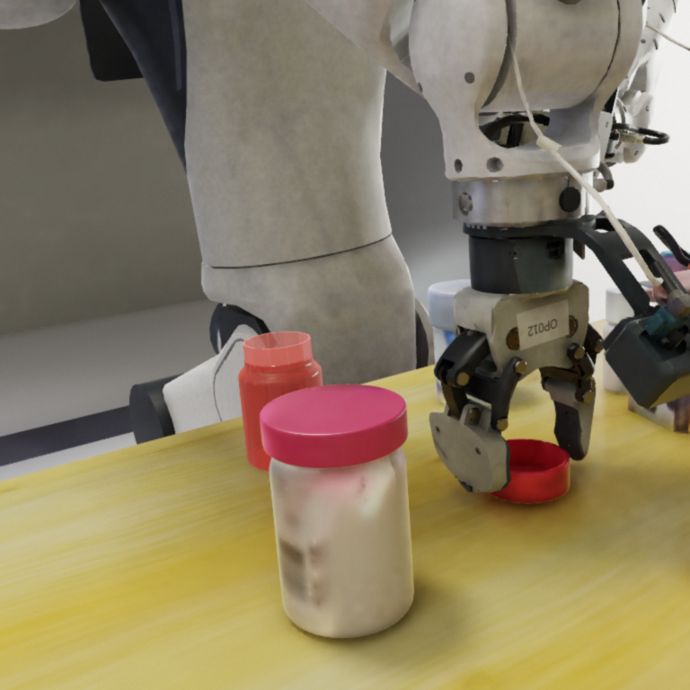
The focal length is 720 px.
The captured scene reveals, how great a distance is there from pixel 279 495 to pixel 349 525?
0.033 meters

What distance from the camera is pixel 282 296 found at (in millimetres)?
740

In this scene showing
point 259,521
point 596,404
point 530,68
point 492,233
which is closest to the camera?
point 530,68

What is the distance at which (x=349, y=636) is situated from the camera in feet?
1.034

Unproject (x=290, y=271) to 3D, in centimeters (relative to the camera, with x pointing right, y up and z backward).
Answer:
(-5.6, 7.5, -74.3)

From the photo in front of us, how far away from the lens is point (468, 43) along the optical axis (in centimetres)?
33.7

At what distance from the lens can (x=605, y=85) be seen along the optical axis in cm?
37.8

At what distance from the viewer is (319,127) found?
72.9 centimetres

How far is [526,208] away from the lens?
366 mm

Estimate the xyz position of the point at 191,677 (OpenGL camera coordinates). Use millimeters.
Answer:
(-64, -138, -301)

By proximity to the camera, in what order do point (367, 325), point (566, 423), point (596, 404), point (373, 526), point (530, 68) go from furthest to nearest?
point (367, 325) > point (596, 404) > point (566, 423) > point (530, 68) > point (373, 526)

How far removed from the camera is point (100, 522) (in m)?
0.440

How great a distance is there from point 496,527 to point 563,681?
0.120 meters

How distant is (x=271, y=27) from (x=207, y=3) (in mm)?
60

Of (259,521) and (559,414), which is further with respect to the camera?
(559,414)

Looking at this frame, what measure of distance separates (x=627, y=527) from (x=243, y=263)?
484 mm

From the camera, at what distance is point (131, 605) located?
1.159 ft

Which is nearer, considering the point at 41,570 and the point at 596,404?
the point at 41,570

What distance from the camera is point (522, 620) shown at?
0.321 m

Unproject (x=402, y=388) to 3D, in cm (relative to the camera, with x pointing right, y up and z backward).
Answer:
(5.1, -3.9, -64.2)

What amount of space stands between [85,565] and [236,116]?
1.506ft

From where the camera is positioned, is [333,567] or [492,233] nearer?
[333,567]

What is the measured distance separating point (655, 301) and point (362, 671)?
41.1cm
